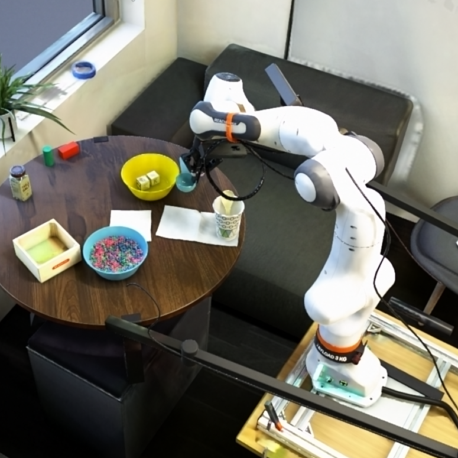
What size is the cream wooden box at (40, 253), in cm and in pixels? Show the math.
Physical size ≈ 14.8 cm
Edges: (23, 263), (70, 236)
Size in pixels = √((70 - 23)² + (263 - 236)²) = 54 px
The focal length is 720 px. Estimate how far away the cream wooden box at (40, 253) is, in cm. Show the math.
Depth = focal length · physical size / size in pixels = 720 · 14.8 / 54 = 197.3 cm
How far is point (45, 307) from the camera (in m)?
1.909
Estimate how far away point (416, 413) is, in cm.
193.9
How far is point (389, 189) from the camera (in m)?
1.811
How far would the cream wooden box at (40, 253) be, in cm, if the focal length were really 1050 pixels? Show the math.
Depth = focal length · physical size / size in pixels = 1050 · 14.8 / 54 = 287.8 cm
